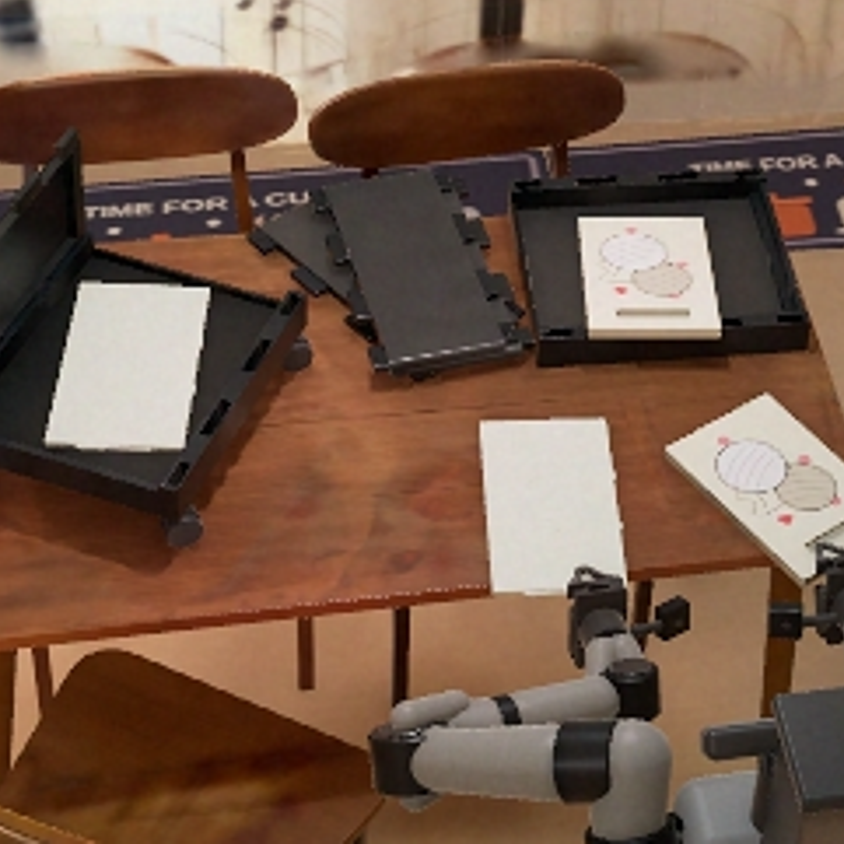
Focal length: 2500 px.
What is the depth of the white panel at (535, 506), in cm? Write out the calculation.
Actual size ≈ 16.3 cm
Opposite edges: (487, 510), (616, 500)
Apparent size = √((616 - 487)² + (510 - 500)²) = 129 px
Depth = focal length × actual size / apparent size = 2500 × 16.3 / 129 = 315.9 cm
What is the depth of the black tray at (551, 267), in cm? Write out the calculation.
Actual size ≈ 38.0 cm
Opposite edges: (518, 274), (787, 257)
Apparent size = √((787 - 518)² + (274 - 257)²) = 270 px
Depth = focal length × actual size / apparent size = 2500 × 38.0 / 270 = 351.9 cm
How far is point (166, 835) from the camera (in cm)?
307.7
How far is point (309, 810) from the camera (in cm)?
312.7
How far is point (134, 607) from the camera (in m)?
2.968
